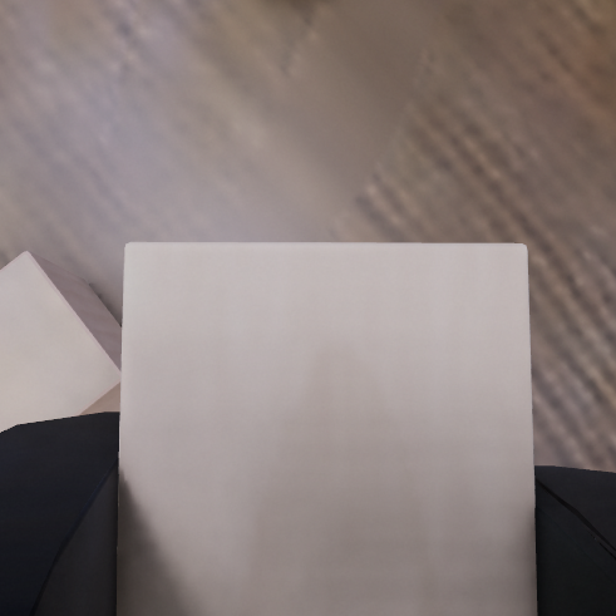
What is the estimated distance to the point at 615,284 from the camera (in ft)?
0.53

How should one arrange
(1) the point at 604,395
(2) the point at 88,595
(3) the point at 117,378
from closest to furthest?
(2) the point at 88,595 < (3) the point at 117,378 < (1) the point at 604,395

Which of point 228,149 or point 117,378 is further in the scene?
point 228,149

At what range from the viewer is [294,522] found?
54 millimetres

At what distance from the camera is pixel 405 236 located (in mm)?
164

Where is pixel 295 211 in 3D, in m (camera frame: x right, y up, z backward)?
(-0.003, 0.021, -0.166)

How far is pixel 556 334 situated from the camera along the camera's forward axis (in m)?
0.16

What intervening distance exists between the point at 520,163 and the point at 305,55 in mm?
52

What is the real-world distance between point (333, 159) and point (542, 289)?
0.170ft

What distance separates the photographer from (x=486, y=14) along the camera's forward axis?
0.558ft

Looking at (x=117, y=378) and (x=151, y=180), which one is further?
(x=151, y=180)

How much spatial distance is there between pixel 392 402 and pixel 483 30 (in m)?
0.14

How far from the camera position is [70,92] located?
0.17 metres

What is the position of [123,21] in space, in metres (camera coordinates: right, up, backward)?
(-0.041, 0.063, -0.173)

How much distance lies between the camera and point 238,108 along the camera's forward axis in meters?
0.17

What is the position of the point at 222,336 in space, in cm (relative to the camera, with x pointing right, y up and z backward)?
(-0.6, -0.2, -5.6)

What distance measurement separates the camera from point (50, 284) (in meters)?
0.13

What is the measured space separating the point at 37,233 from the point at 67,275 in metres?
0.02

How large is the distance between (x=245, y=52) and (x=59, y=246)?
0.06m

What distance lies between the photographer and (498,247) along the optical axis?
57 mm

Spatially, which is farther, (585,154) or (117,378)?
(585,154)

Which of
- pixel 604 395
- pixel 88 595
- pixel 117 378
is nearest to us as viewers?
pixel 88 595
